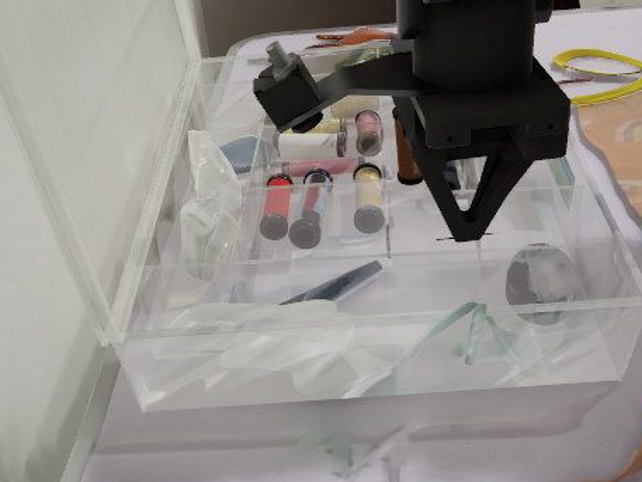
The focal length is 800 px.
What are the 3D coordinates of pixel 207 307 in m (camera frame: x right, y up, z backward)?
(-0.058, -0.034, -0.408)

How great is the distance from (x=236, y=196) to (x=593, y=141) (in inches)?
10.27

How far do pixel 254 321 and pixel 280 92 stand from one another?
4.40 inches

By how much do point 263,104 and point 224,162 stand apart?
0.158m

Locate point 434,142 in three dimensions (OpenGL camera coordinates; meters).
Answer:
(0.050, 0.044, -0.358)

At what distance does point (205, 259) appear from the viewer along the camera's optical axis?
46.7 cm

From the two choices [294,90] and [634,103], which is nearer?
[294,90]

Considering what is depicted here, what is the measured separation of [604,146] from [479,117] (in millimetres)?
256

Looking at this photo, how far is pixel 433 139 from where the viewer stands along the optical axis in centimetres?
35.8

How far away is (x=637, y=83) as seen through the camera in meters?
0.644

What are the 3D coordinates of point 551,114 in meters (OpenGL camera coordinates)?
(0.101, 0.055, -0.355)

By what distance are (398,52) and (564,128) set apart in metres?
0.097

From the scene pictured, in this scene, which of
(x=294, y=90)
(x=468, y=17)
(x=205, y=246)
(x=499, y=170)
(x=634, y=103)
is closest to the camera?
(x=468, y=17)

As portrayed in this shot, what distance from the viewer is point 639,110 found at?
0.613m

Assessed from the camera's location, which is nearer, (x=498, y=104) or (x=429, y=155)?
(x=498, y=104)

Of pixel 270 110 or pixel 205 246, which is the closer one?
pixel 270 110

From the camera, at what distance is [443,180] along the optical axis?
0.410 metres

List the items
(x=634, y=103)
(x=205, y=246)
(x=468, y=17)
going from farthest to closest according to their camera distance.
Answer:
(x=634, y=103), (x=205, y=246), (x=468, y=17)

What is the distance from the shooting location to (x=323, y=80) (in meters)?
0.400

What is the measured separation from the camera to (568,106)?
35.5 cm

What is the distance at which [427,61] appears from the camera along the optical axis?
0.375m

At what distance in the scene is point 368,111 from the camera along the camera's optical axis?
619 millimetres
